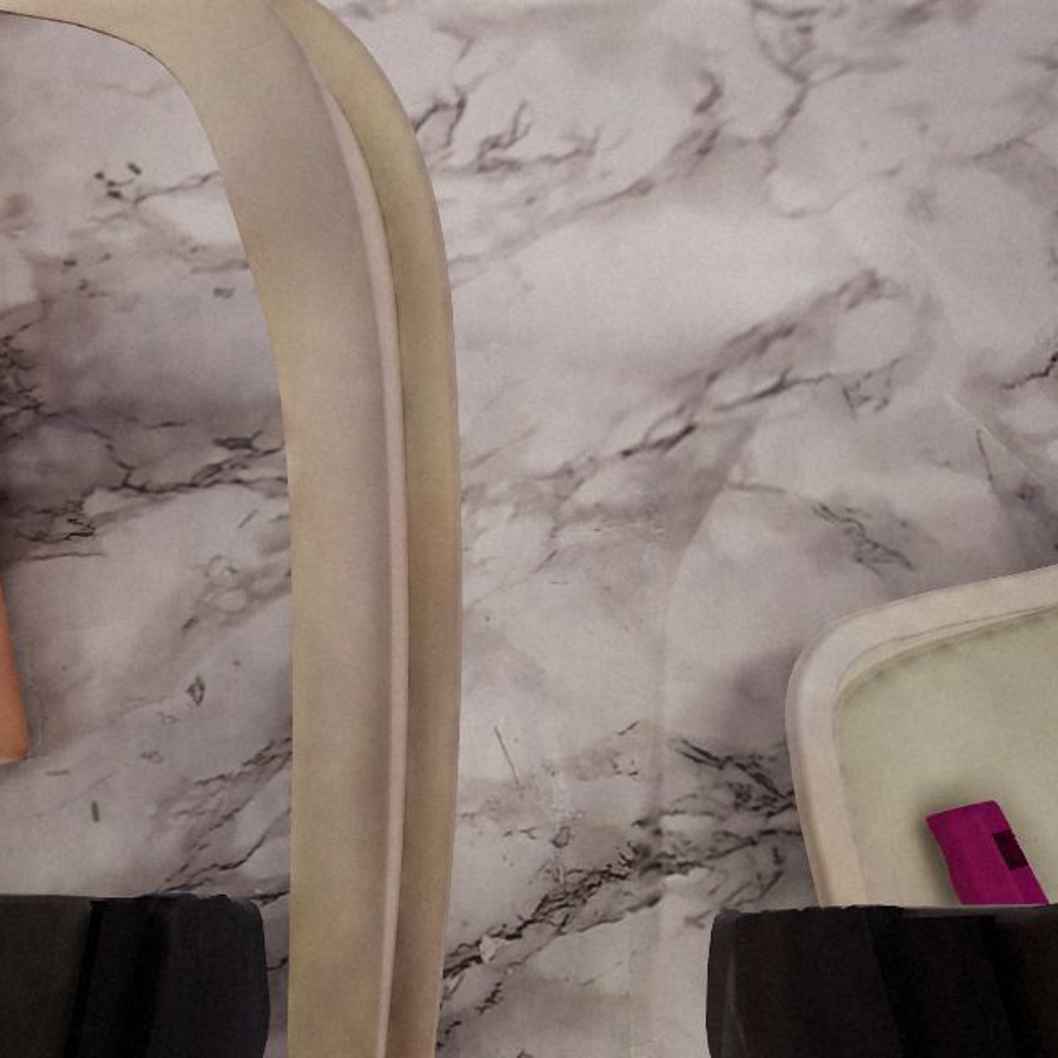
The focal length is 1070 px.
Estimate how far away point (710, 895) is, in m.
0.37
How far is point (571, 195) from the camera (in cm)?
42.3
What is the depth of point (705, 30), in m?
0.44
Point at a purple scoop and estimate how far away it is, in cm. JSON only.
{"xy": [974, 870], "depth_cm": 34.7}
